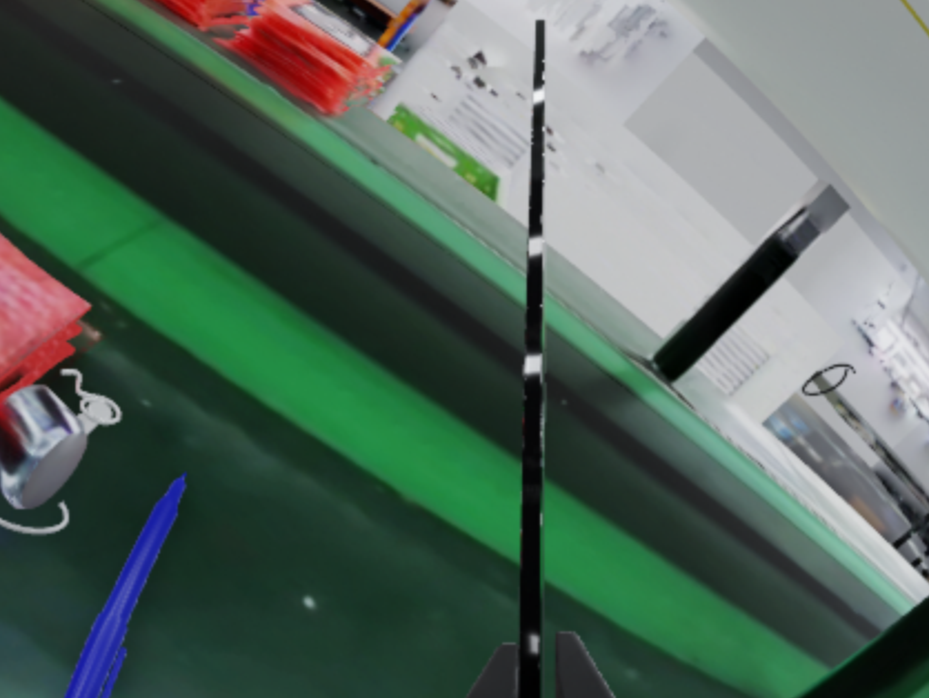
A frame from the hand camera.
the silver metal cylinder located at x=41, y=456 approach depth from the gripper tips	9 centimeters.
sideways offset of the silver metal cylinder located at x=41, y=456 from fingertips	Left 18 centimeters.
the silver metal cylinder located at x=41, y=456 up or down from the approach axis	Down.
